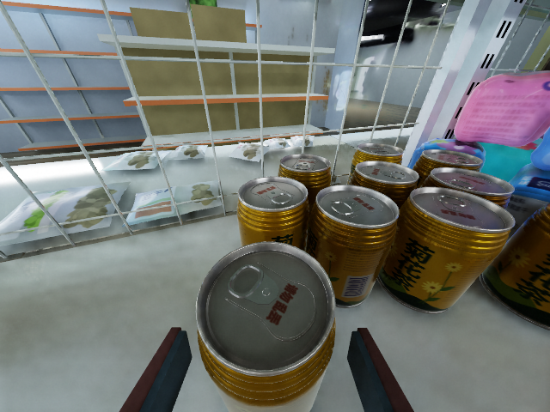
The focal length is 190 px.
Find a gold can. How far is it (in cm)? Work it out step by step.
Position in the image: (248, 349)
Opposite edges: (197, 326), (336, 326)
Span in the image = 336 - 197 = 139 px
True span ≈ 5.1 cm
Distance from the camera = focal length · true span / span in the image = 190 · 5.1 / 139 = 7.0 cm
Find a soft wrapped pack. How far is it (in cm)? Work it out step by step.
Position in the image: (512, 115)
Opposite edges: (501, 73), (501, 145)
Span in the image = 145 - 73 = 72 px
True span ≈ 8.9 cm
Distance from the camera = focal length · true span / span in the image = 190 · 8.9 / 72 = 23.5 cm
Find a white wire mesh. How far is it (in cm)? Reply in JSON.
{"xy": [15, 30], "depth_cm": 13.6}
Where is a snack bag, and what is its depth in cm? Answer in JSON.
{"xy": [253, 154], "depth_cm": 42.5}
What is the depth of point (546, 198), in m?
0.178
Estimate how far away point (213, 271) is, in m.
0.090
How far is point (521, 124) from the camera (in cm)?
23.5
